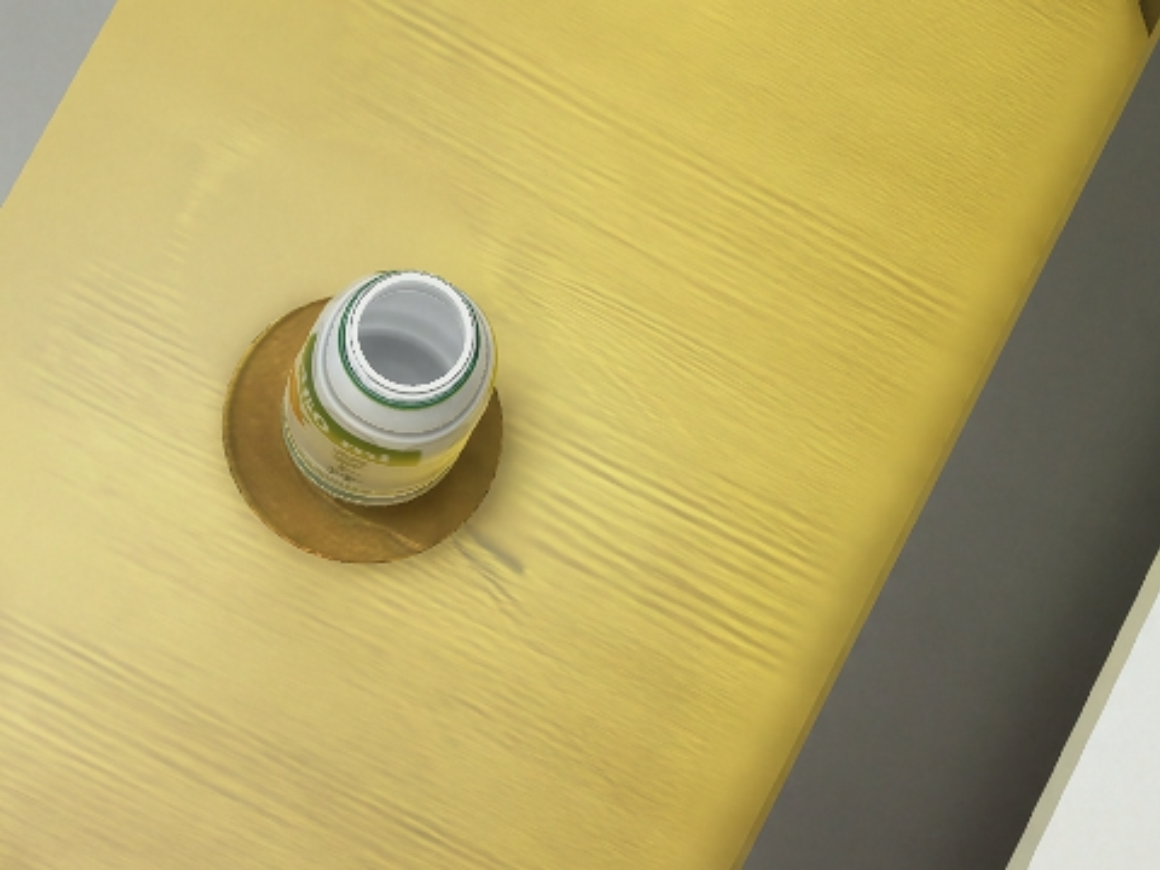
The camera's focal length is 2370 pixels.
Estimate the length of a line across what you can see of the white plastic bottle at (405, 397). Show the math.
True span: about 5.6 cm
Endpoints: (307, 341), (470, 434)
Span in the image = sqrt((470 - 307)^2 + (434 - 341)^2) = 188 px
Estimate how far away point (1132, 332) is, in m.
0.788
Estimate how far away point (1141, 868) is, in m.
0.560
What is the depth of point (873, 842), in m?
0.748
